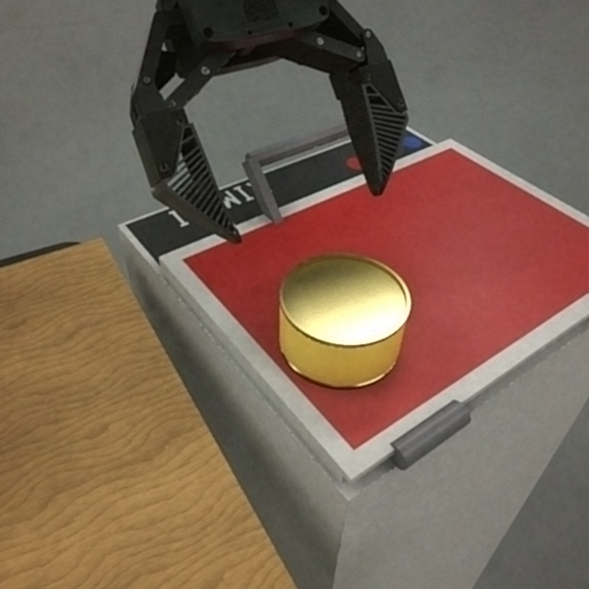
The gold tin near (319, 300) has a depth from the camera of 340mm.
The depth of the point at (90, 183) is 2128mm.
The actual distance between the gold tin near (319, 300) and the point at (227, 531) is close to 132mm.
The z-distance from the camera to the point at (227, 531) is 294mm.
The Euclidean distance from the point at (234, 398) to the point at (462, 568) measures 452mm.
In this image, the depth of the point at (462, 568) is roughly 692mm.
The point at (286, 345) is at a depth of 344mm.
